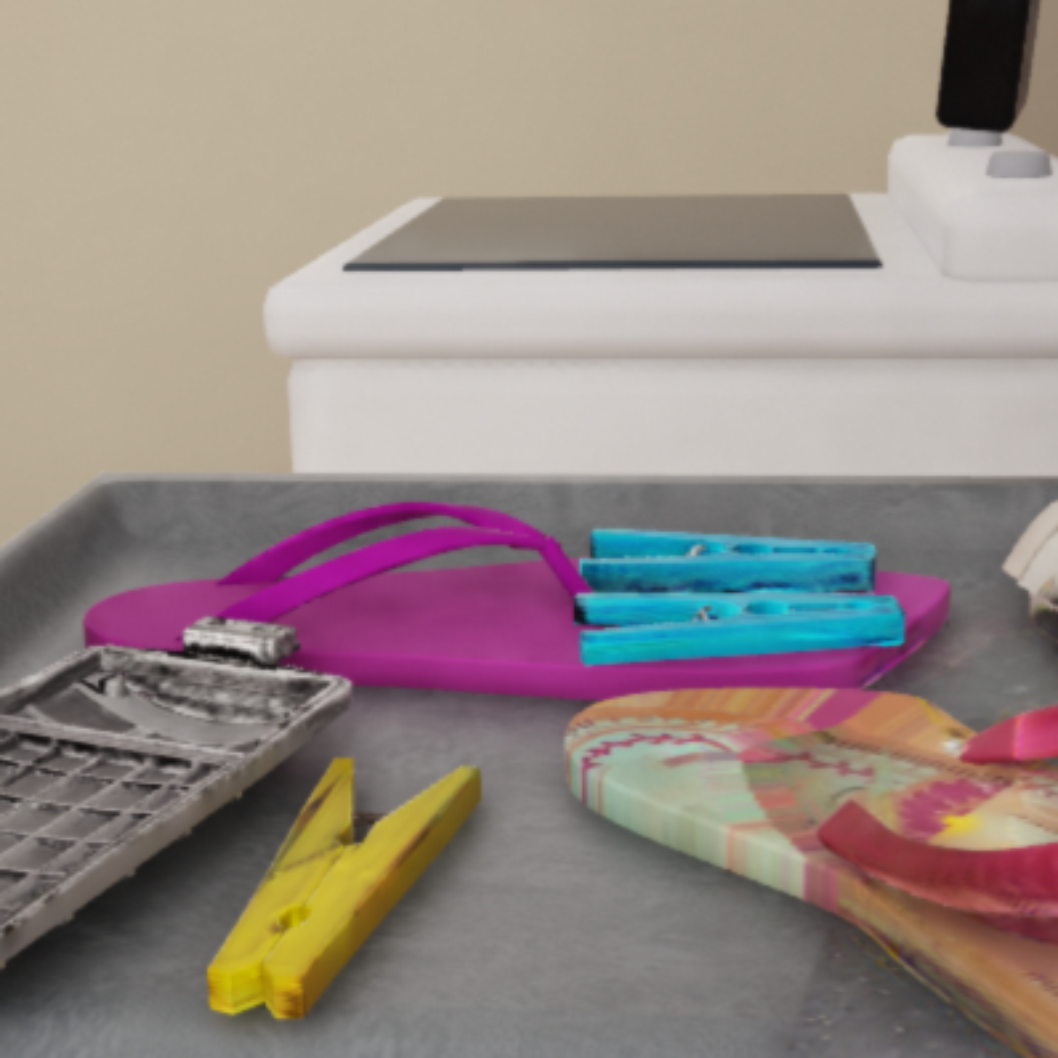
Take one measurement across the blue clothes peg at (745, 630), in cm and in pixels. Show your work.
Real size: about 8.4 cm
Edge pixels: (584, 630), (903, 630)
Size in the image = 903 - 584 = 319 px
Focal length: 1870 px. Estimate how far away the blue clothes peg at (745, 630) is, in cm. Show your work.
Depth = focal length * real size / size in the image = 1870 * 8.4 / 319 = 49.2 cm
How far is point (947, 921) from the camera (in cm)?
34.3
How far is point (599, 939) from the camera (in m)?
0.359
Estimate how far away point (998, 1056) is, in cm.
31.7
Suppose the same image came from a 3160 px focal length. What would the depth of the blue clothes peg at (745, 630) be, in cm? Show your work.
Depth = focal length * real size / size in the image = 3160 * 8.4 / 319 = 83.2 cm
